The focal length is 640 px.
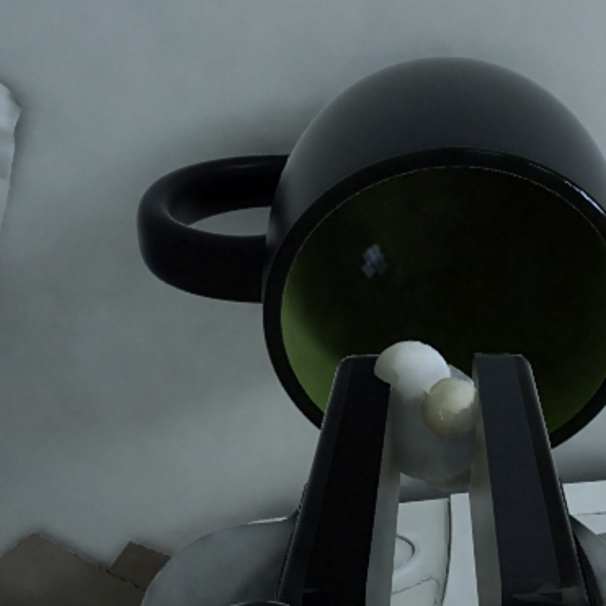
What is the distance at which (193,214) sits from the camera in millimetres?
206

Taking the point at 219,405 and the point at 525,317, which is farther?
the point at 219,405

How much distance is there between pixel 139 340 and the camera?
0.29 meters

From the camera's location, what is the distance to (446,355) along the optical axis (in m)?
0.22

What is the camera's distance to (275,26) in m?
0.22

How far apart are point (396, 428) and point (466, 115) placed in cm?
8.5

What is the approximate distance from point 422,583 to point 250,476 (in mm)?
106

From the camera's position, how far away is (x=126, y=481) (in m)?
0.34

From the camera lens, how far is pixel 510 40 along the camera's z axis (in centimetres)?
20.9

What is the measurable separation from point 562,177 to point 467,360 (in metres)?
0.10

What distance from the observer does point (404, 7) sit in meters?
0.21

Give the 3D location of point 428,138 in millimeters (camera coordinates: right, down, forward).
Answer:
(27, -34, 129)

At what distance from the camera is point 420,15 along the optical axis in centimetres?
21.1

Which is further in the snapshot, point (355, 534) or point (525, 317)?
point (525, 317)

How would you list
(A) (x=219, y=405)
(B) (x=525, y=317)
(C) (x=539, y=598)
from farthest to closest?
1. (A) (x=219, y=405)
2. (B) (x=525, y=317)
3. (C) (x=539, y=598)

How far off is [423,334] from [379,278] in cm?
2.7

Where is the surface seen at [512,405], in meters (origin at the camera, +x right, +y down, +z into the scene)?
(0.023, 0.011, 0.067)

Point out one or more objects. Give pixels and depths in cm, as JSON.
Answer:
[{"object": "black mug", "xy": [446, 242], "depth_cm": 23.9}, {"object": "brown cardboard", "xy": [36, 572], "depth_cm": 37.5}]
